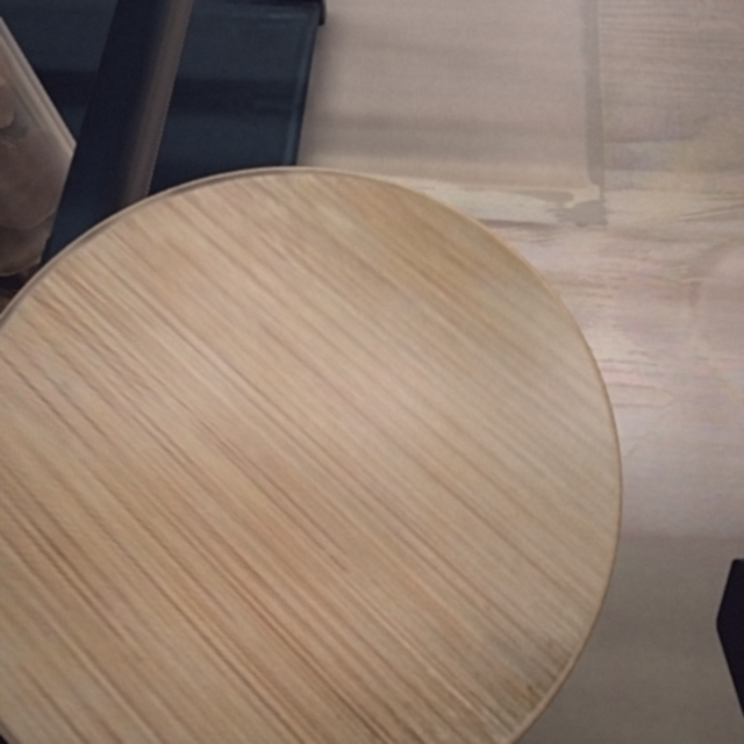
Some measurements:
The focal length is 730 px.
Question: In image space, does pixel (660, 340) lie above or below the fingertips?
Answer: Pixel (660, 340) appears above the fingertips in the camera image.

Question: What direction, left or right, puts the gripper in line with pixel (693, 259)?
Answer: Right, that's it.

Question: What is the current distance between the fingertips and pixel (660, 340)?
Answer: approx 17.3cm

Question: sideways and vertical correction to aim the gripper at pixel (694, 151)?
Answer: Just 11.7cm right and 2.5cm up.

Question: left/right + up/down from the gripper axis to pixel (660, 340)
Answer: Move 9.3cm right and 2.5cm down.

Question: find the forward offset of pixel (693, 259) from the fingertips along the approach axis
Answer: About 16.6cm, forward only.

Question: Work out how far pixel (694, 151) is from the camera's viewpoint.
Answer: Pixel (694, 151) sits about 27.5cm away.

